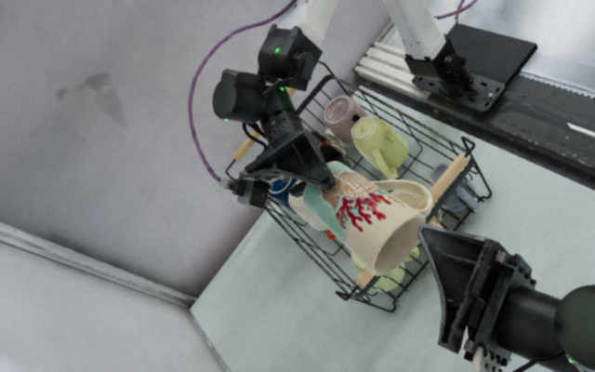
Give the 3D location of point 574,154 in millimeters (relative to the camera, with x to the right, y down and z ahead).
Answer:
(474, -53, 868)

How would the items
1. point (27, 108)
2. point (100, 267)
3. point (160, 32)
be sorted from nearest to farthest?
point (27, 108) < point (160, 32) < point (100, 267)

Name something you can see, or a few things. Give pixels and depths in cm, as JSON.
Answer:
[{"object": "black wire dish rack", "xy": [445, 182], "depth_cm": 76.1}, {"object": "light green cup", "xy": [373, 132], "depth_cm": 97.1}, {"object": "cream patterned cup", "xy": [376, 219], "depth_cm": 58.7}]

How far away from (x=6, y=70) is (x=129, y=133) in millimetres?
244

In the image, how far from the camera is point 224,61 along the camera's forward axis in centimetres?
107.9

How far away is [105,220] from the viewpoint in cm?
107.7

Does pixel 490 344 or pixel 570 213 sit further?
pixel 570 213

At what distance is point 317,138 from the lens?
700 mm

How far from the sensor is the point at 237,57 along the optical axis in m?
1.09

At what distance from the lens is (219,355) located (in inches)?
44.73

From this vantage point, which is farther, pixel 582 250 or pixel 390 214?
pixel 582 250

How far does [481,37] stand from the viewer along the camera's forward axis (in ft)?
3.54

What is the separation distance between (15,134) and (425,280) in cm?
78.6

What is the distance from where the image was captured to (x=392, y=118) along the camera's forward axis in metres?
1.15

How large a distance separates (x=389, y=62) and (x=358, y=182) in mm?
692

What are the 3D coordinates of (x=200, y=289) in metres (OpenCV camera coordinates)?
(-0.251, 0.268, 1.310)

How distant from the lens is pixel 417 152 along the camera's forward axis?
3.490 ft

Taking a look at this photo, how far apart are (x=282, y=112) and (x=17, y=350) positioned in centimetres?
50.9
